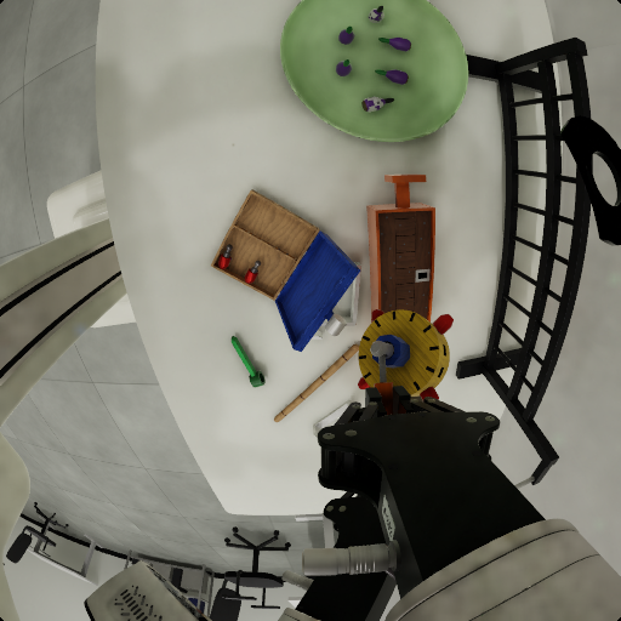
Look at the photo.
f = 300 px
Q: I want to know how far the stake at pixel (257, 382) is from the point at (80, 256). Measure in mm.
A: 474 millimetres
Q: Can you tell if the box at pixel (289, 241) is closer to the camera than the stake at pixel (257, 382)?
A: yes
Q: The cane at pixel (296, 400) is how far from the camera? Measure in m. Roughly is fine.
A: 0.42 metres
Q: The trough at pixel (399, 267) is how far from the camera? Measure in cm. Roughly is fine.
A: 31 centimetres
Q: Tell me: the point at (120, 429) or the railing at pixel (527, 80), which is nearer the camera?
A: the railing at pixel (527, 80)
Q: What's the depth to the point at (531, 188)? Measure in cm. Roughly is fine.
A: 30 centimetres
